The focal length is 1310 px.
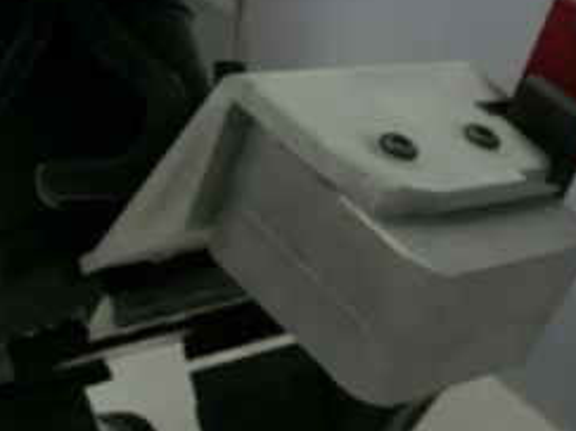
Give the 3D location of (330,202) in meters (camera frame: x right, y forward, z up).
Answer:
(0.006, 0.178, 0.002)

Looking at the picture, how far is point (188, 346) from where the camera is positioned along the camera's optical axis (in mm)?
273

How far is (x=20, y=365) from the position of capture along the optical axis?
0.814ft

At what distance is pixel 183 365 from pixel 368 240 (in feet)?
1.427

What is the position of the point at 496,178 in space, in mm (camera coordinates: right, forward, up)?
(30, 188, 5)

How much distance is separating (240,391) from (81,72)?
107 mm

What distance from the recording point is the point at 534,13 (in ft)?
2.195

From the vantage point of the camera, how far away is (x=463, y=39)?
2.408 ft

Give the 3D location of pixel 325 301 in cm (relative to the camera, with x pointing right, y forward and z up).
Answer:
(0.5, 18.1, -1.2)

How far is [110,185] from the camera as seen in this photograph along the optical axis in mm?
220

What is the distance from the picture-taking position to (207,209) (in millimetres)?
199

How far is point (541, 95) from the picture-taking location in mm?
202

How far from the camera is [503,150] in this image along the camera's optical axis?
0.197m

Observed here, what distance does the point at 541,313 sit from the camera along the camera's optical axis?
195mm
